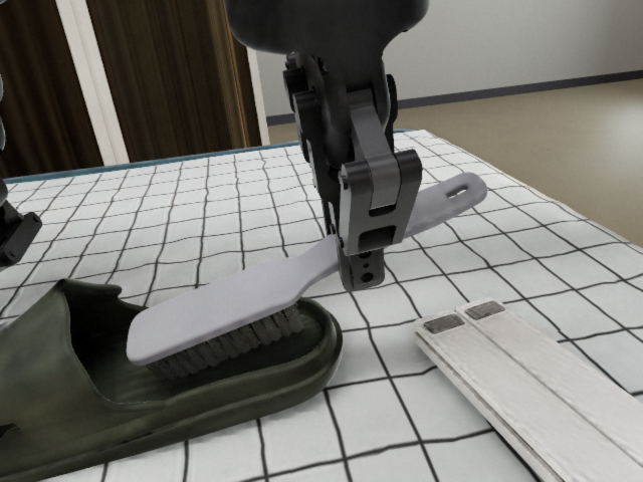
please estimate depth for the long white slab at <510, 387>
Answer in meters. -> 0.234
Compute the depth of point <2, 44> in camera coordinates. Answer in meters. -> 0.741
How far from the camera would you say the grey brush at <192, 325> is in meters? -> 0.251
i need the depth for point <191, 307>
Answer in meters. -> 0.262
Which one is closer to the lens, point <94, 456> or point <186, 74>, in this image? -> point <94, 456>
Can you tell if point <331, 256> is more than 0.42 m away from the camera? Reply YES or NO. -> NO.
